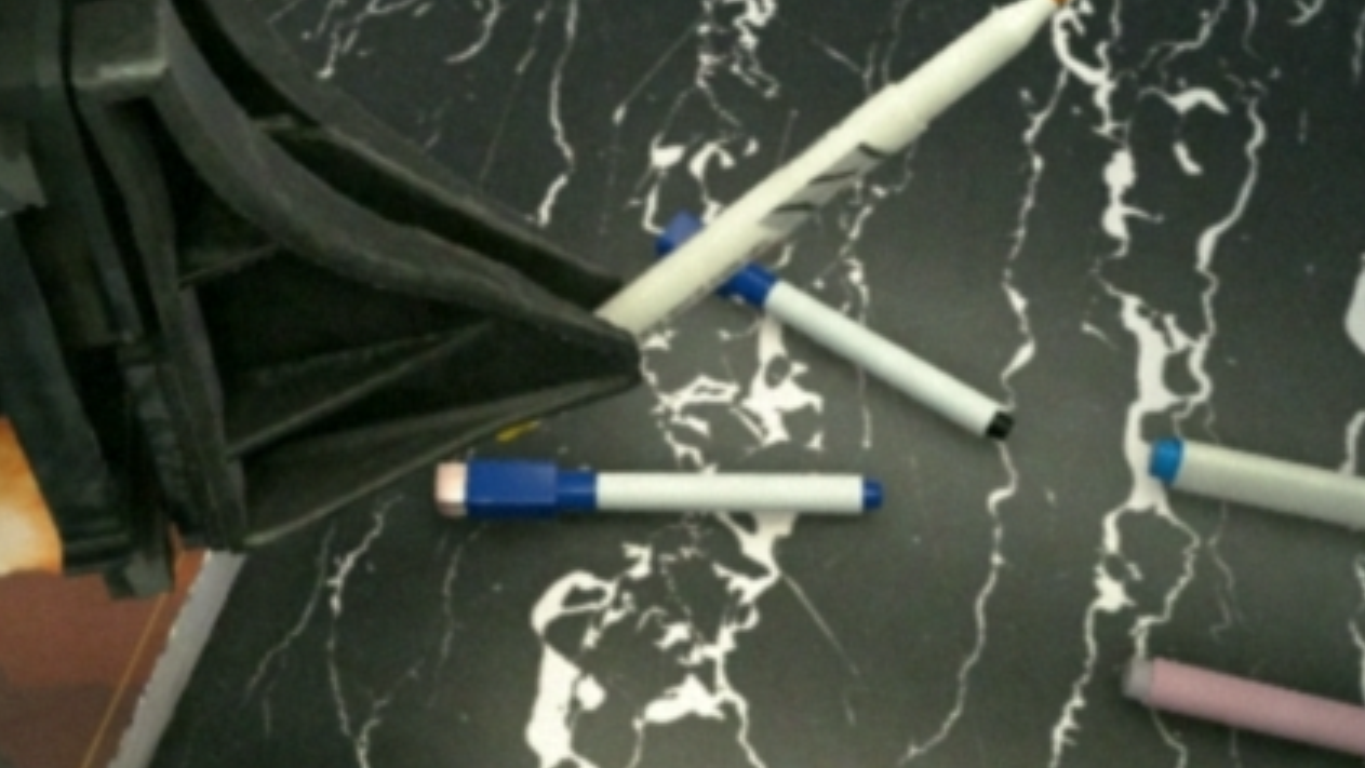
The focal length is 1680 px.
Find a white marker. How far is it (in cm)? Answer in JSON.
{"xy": [928, 380], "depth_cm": 43.8}
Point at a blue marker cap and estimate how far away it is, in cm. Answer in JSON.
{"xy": [468, 497], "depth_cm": 42.3}
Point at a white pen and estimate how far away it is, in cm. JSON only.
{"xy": [679, 270], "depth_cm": 30.3}
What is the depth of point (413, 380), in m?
0.298
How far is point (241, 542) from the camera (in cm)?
28.6
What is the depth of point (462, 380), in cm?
30.1
